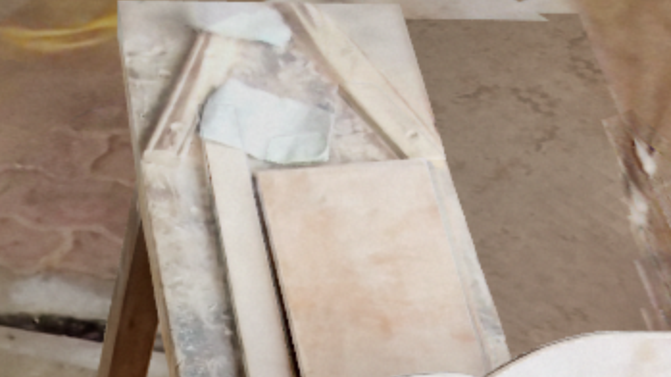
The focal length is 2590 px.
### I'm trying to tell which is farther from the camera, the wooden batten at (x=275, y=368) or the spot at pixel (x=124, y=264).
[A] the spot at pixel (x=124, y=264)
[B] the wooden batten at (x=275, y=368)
A

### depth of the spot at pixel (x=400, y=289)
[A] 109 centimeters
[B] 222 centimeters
B

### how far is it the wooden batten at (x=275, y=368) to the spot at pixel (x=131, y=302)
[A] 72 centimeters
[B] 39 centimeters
B

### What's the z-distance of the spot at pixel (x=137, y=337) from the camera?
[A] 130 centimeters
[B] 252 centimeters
B

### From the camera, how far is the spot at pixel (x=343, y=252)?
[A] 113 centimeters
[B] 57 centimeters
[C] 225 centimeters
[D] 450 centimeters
C

